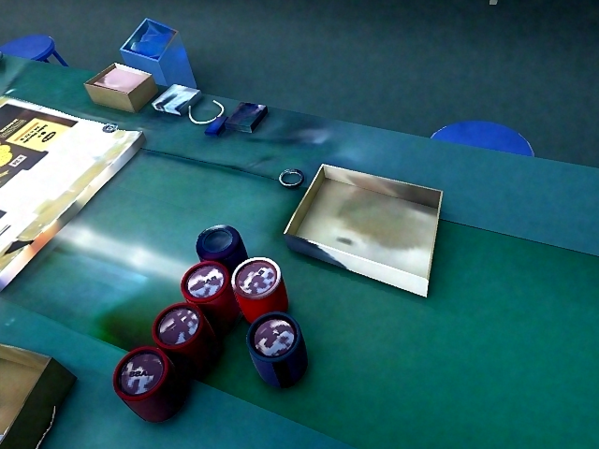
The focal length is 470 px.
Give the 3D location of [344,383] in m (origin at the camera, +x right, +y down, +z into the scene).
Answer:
(0.064, 0.226, 0.664)

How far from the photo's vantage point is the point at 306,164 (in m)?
0.983

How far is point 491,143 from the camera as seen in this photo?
4.593 feet

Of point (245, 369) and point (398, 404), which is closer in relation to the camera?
point (398, 404)

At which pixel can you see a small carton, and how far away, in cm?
[134, 88], 117.2 cm

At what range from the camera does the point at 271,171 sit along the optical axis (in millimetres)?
981

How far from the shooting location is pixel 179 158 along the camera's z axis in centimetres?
105.4

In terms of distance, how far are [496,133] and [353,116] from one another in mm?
984

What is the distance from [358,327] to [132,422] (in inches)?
13.93

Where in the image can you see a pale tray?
(362, 231)

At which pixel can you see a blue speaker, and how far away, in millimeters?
[263,340], 630 millimeters

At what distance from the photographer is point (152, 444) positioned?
2.096ft

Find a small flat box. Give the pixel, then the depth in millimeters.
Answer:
[253,112], 1096 millimeters

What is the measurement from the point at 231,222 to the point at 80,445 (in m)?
0.436

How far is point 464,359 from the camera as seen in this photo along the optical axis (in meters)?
0.665

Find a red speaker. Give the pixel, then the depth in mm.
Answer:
[253, 282], 696 mm

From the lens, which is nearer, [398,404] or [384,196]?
[398,404]

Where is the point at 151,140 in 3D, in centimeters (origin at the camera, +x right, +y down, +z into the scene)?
(-35.1, -19.8, 110.8)

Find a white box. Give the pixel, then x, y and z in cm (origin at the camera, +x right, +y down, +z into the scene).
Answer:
(173, 102), at (-31.3, -30.4, 116.5)

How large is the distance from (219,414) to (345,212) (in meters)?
0.412

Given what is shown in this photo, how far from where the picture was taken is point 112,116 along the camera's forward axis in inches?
47.24

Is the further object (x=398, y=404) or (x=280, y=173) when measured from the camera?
(x=280, y=173)

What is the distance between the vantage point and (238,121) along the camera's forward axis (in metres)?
1.081
